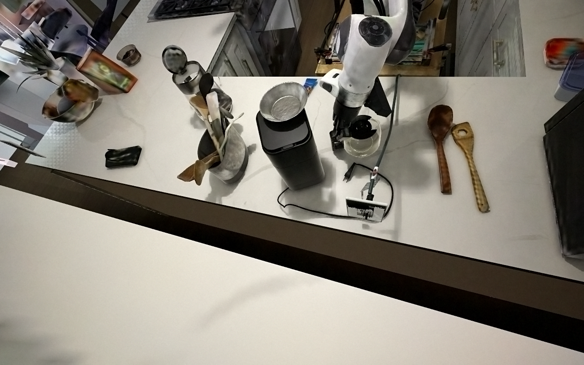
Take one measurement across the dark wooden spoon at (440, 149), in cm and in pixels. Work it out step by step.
Real span ≈ 23.6 cm
Edges: (440, 104), (440, 178)
Span in pixels = 178 - 104 = 74 px
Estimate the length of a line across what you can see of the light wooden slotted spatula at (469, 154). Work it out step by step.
Real span ≈ 29.4 cm
Edges: (458, 123), (489, 210)
Span in pixels = √((489 - 458)² + (210 - 123)²) = 92 px
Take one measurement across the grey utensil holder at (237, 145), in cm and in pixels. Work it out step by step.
Real span ≈ 17.8 cm
Edges: (220, 179), (243, 140)
Span in pixels = √((243 - 220)² + (179 - 140)²) = 45 px
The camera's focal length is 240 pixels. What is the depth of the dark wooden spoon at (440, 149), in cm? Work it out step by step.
Depth = focal length × real span / span in pixels = 240 × 23.6 / 74 = 76.5 cm
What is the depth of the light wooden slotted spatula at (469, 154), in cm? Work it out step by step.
Depth = focal length × real span / span in pixels = 240 × 29.4 / 92 = 76.7 cm
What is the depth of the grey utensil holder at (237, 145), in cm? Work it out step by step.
Depth = focal length × real span / span in pixels = 240 × 17.8 / 45 = 94.9 cm
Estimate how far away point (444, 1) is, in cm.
114.1
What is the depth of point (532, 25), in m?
0.858
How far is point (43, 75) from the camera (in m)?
1.268
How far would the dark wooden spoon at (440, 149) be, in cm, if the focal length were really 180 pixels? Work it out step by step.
Depth = focal length × real span / span in pixels = 180 × 23.6 / 74 = 57.4 cm
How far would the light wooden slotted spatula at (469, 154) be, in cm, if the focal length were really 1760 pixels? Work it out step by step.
Depth = focal length × real span / span in pixels = 1760 × 29.4 / 92 = 562.4 cm
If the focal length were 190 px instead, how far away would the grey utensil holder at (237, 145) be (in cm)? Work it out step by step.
Depth = focal length × real span / span in pixels = 190 × 17.8 / 45 = 75.2 cm
